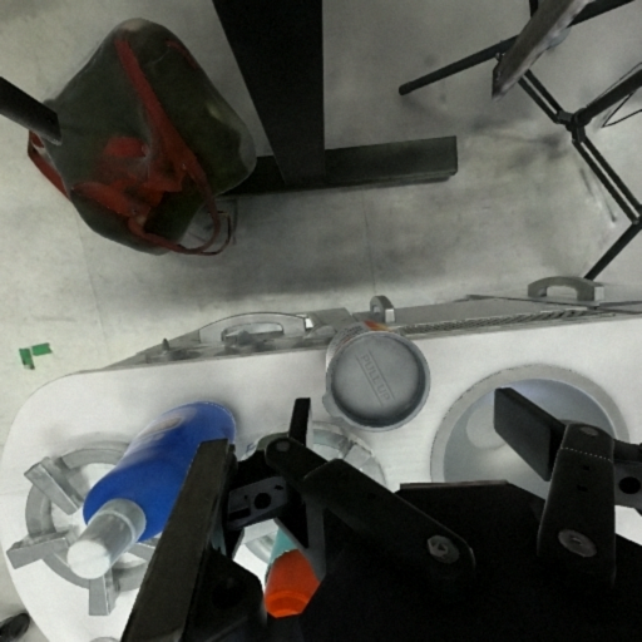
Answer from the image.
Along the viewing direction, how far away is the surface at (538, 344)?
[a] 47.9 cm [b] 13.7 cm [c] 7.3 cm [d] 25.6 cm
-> [d] 25.6 cm
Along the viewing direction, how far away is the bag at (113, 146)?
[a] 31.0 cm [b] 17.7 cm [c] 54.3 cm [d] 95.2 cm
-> [c] 54.3 cm
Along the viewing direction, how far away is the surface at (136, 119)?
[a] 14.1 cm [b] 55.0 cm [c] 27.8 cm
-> [b] 55.0 cm
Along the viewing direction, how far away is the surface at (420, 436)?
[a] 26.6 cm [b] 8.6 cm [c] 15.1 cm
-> [a] 26.6 cm
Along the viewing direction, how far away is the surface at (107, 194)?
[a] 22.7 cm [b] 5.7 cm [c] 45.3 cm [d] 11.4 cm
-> [c] 45.3 cm
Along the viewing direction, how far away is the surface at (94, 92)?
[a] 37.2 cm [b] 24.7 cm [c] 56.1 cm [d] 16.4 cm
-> [c] 56.1 cm
